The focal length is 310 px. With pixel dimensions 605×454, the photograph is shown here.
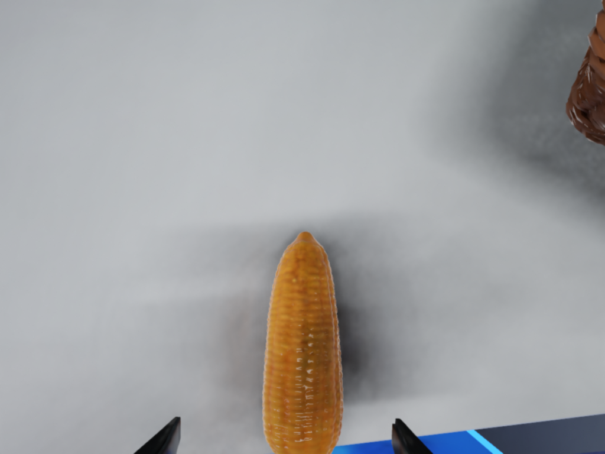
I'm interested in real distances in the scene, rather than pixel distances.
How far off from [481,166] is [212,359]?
24.5cm

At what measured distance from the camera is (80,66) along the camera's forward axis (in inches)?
10.20

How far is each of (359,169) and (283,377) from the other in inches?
6.10

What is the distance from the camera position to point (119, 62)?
259 mm

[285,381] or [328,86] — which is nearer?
[285,381]

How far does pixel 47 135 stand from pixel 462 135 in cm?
32.9

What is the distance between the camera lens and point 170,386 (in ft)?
0.708

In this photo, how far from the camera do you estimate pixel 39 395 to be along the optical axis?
0.707 ft

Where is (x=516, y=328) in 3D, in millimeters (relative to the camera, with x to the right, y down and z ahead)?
(151, 72, 220)

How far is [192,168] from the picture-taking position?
243mm

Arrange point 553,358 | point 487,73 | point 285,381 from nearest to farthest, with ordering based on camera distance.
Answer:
point 285,381 < point 553,358 < point 487,73

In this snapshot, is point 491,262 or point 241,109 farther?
point 241,109

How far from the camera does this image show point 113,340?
0.221 m

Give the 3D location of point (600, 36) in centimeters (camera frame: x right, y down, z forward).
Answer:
(11.0, -7.0, 11.5)

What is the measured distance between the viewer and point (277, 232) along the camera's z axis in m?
0.234

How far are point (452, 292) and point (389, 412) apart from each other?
0.093 metres

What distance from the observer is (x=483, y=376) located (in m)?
0.215
